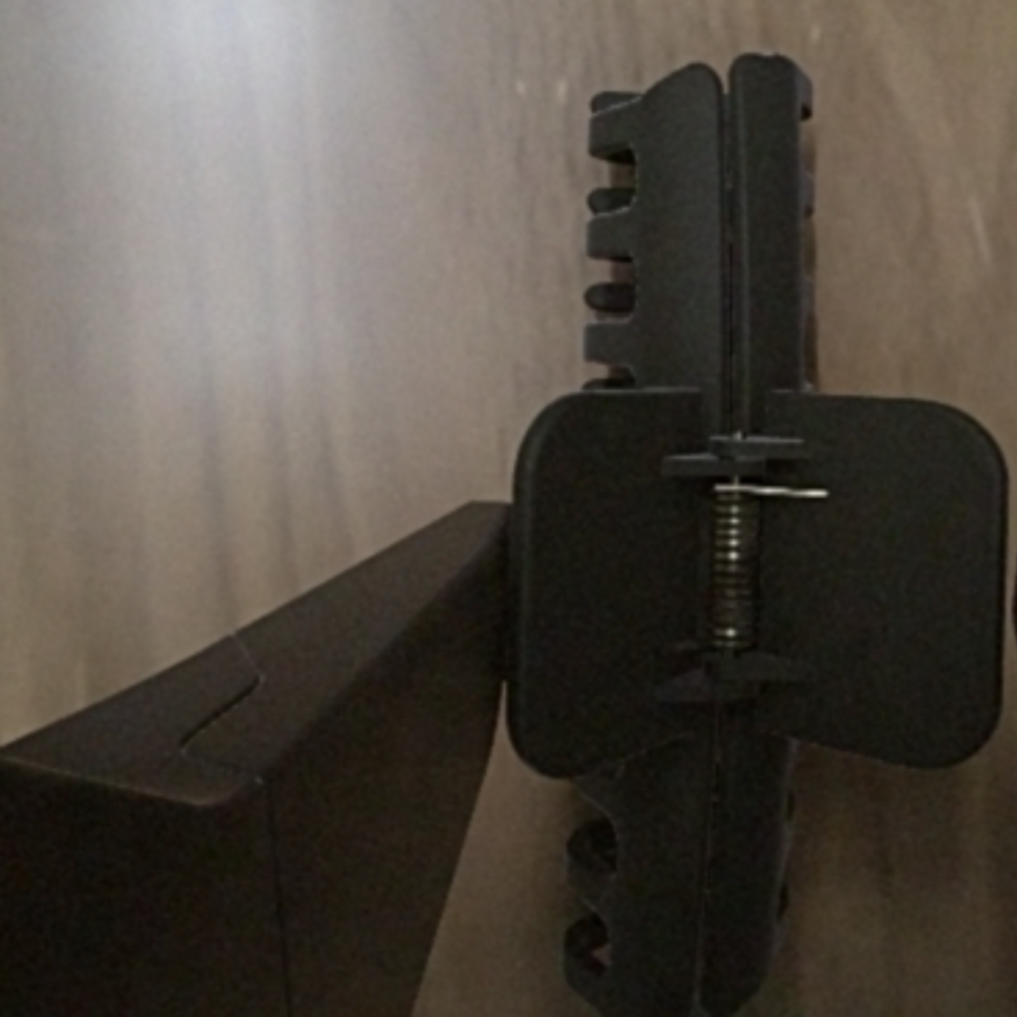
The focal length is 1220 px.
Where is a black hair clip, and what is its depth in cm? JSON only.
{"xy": [675, 578], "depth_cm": 11.7}
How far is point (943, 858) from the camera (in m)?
0.165
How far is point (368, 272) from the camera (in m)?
0.154
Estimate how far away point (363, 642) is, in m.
0.074
